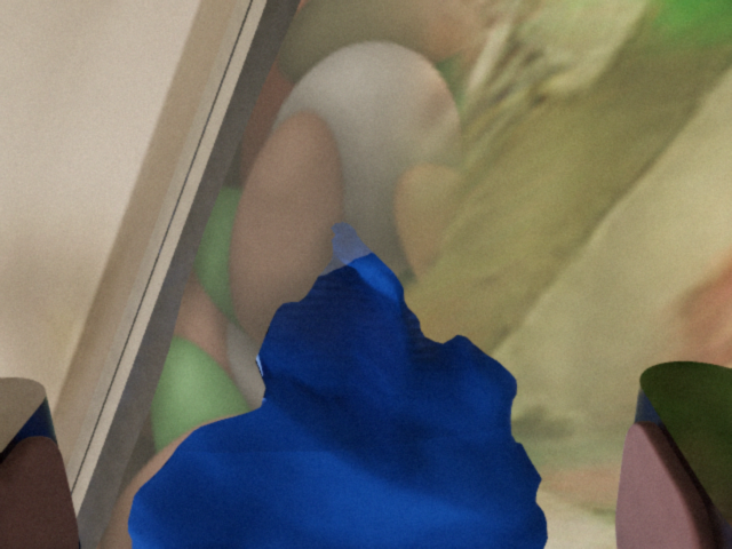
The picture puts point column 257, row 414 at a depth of 0.179 m.
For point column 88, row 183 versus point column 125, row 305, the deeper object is point column 125, row 305.
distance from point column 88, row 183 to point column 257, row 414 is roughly 0.082 m
